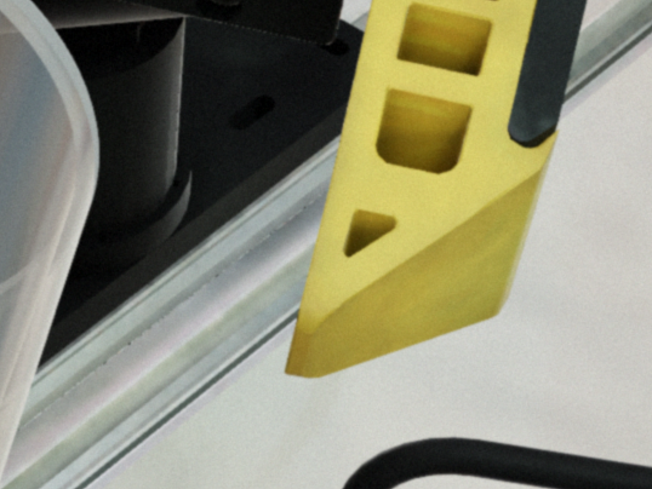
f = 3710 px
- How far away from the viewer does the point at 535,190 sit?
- roughly 45.4 cm
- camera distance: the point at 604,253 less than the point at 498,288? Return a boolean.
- false
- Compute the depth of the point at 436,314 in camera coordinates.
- roughly 46.3 cm
